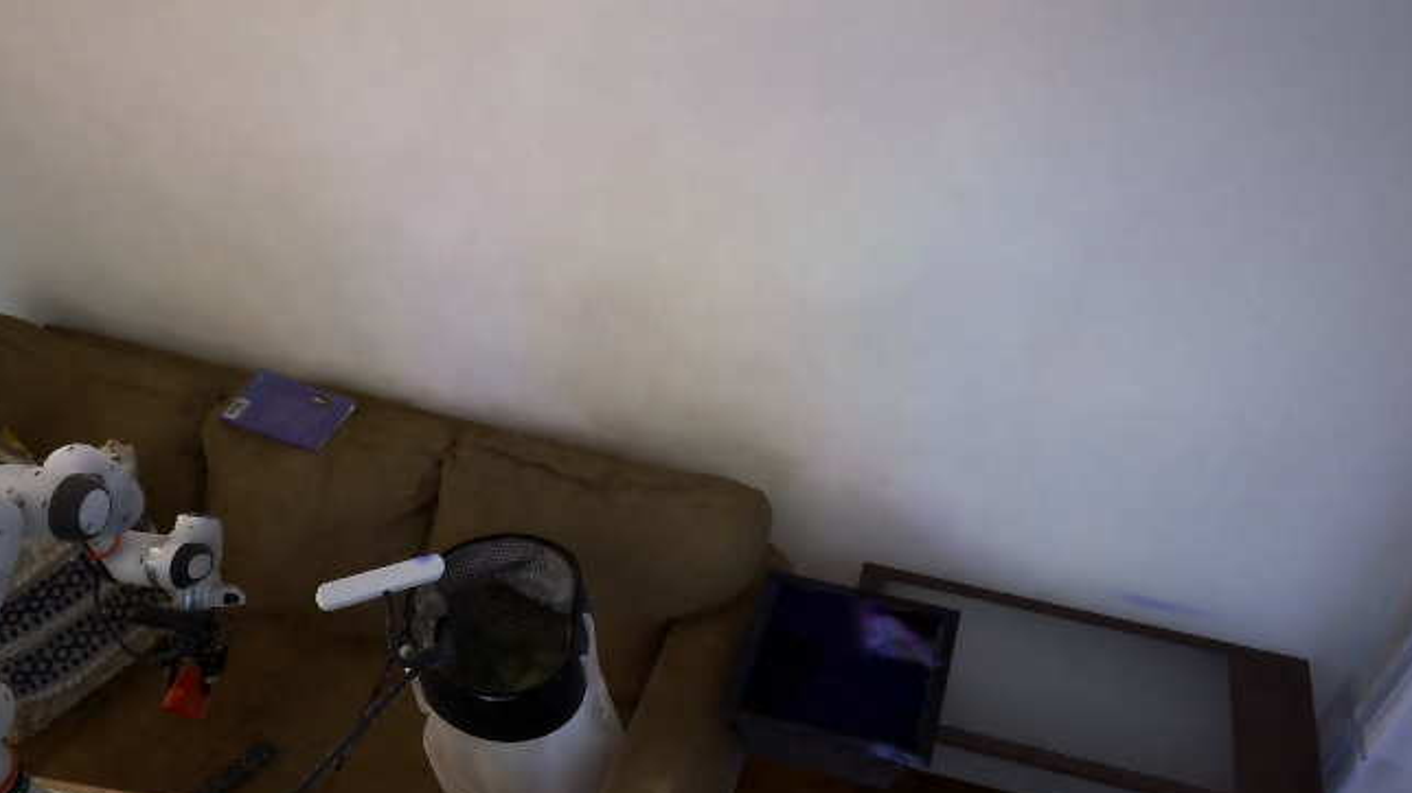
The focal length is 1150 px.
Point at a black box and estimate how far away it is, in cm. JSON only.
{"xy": [840, 756], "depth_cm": 203.9}
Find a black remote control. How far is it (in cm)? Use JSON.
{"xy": [235, 767], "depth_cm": 222.1}
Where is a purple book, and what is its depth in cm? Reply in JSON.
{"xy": [253, 410], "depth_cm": 242.3}
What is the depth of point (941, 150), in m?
1.841
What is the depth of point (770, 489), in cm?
245.3
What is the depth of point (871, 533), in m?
2.462
